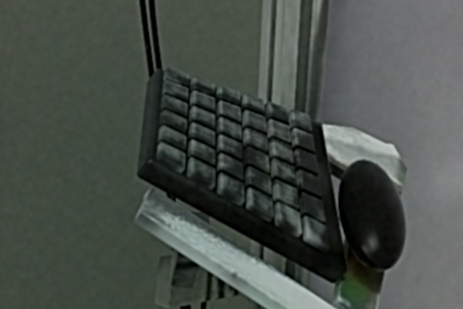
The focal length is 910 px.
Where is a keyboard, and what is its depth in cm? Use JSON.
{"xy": [275, 195], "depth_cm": 40.3}
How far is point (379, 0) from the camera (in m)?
0.580
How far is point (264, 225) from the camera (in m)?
0.387
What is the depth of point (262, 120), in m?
0.441
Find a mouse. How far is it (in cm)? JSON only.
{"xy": [380, 228], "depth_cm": 40.3}
